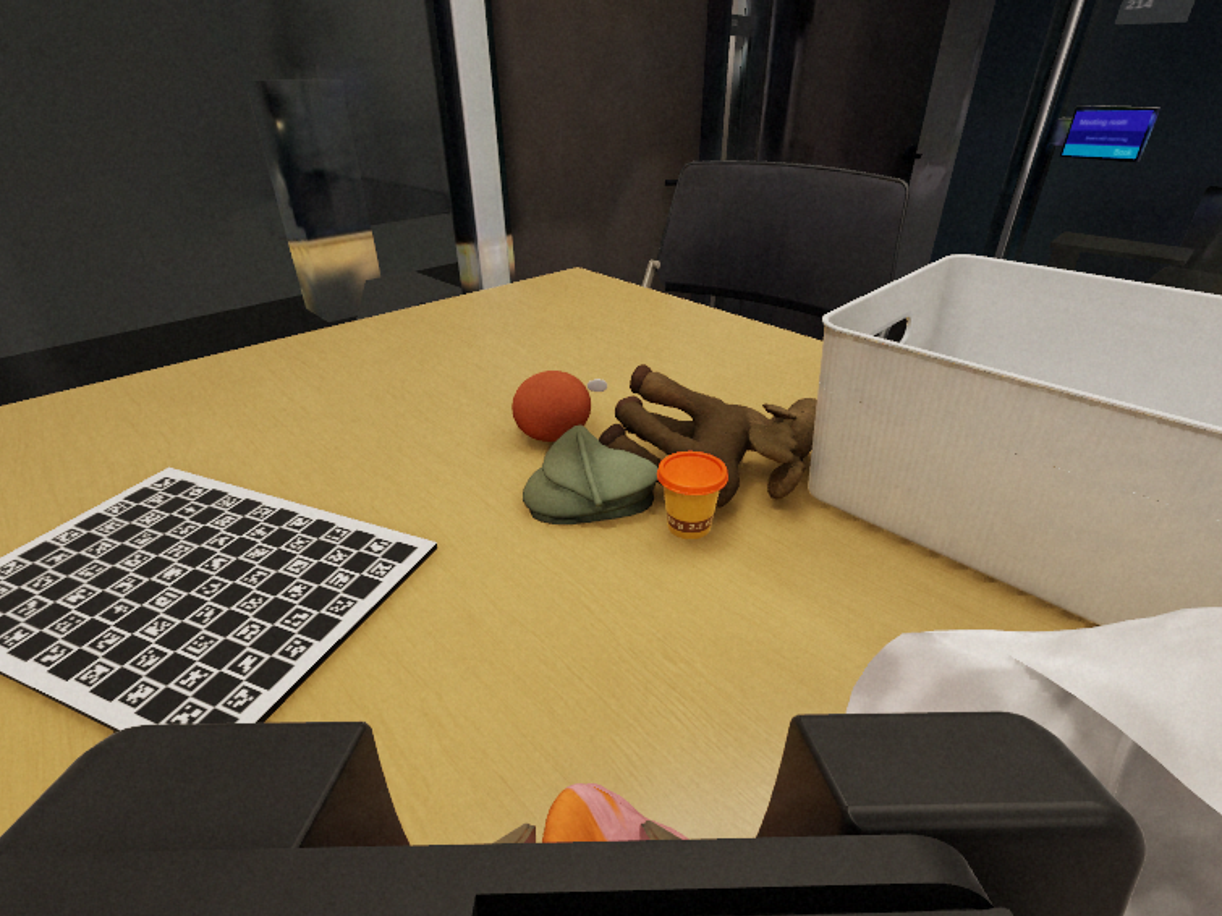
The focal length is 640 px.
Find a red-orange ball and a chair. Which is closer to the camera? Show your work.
Red-orange ball: pixel (549, 418), depth ≈ 62.6 cm
Chair: pixel (724, 238), depth ≈ 134.3 cm
Comparison: 62.6 < 134.3
Closer to the camera: red-orange ball
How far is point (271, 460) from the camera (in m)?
0.639
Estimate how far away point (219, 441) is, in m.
0.674
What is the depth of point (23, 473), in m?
0.623
